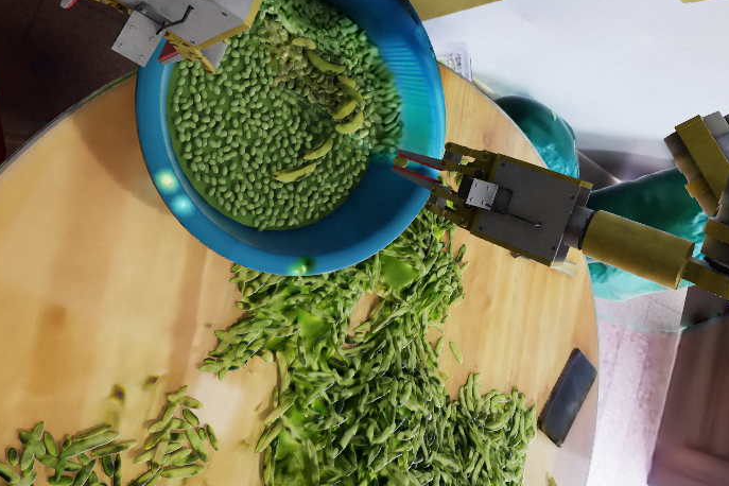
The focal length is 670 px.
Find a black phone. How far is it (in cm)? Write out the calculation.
Pixel: (563, 398)
Edge pixels: (547, 436), (586, 358)
Size in pixels = √((586 − 547)² + (436 − 358)²) = 87 px
Actual size ≈ 16.2 cm
Depth = focal length × actual size ÷ size in pixels = 670 × 16.2 ÷ 87 = 124.8 cm
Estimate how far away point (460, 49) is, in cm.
183.7
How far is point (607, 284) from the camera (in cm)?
220.4
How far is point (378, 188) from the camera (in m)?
0.884
